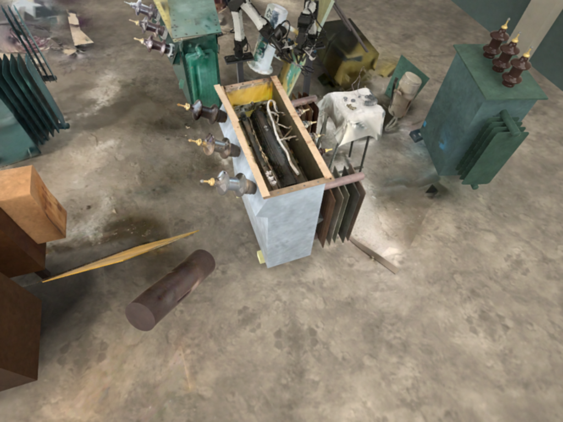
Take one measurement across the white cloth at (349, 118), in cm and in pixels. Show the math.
True size ≈ 37.6 cm
Opposite edges: (346, 91), (353, 140)
Size in pixels = √((353 - 346)² + (140 - 91)²) = 49 px
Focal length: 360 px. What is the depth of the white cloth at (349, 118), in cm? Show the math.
Distance from the camera = focal length × true size / size in pixels = 360 × 37.6 / 49 = 276.2 cm
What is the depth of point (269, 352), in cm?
231.1
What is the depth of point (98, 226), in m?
2.782
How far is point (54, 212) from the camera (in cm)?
235.1
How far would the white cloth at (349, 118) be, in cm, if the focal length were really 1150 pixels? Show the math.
Distance from the camera = focal length × true size / size in pixels = 1150 × 37.6 / 49 = 882.4 cm
